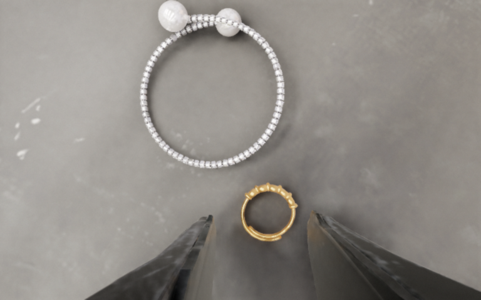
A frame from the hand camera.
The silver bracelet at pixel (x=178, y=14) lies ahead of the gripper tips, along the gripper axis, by 5.3 cm.
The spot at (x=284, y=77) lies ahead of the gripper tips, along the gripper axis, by 5.2 cm.
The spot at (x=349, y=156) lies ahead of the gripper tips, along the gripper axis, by 2.8 cm.
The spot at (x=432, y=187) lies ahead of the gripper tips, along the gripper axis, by 1.8 cm.
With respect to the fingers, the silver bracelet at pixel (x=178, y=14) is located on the left.
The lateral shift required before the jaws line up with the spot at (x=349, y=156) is 3.6 cm right.
